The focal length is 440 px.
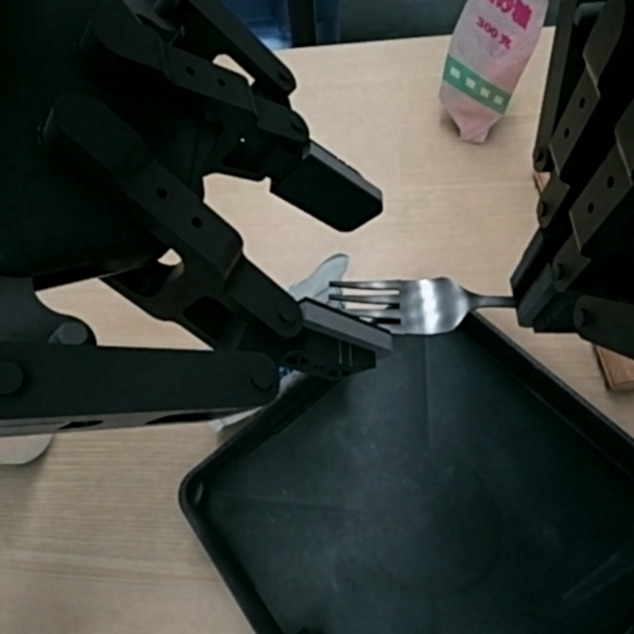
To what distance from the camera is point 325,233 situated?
0.47 metres

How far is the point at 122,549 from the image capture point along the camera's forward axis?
35.2 cm

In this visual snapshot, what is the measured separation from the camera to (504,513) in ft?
1.13

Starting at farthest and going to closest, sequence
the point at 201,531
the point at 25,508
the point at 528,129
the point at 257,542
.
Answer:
the point at 528,129
the point at 25,508
the point at 257,542
the point at 201,531

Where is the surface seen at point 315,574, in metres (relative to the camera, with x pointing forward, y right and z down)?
(0.334, -0.003, 0.188)

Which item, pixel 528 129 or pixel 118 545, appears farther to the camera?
pixel 528 129

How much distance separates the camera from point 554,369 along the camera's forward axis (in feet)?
1.29

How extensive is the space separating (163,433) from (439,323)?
0.980 ft

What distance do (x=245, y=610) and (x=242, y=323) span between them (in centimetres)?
26.2

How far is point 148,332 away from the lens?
1.424ft

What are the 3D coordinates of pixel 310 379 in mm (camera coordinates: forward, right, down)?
(366, -7, 50)

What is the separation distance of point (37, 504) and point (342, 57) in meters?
0.62

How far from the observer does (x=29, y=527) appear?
1.191ft

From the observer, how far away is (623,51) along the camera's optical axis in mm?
93

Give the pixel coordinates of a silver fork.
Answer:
[417, 316]

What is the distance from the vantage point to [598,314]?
11.5 centimetres

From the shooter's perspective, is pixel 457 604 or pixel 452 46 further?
pixel 452 46

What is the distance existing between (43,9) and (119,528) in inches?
14.68
